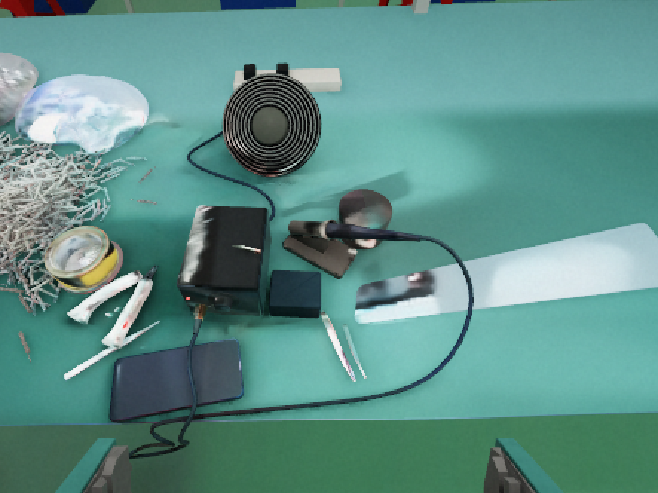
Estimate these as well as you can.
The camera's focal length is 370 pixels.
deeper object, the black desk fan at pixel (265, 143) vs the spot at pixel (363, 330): the black desk fan at pixel (265, 143)
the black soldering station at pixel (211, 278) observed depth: 48.0 cm
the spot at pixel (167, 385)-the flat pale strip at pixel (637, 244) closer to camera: the spot at pixel (167, 385)
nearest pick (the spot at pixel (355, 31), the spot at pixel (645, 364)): the spot at pixel (645, 364)
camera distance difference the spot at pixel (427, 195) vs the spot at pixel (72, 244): 15.0 cm
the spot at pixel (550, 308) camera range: 60.5 cm
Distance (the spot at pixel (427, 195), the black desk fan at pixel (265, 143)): 31.8 cm
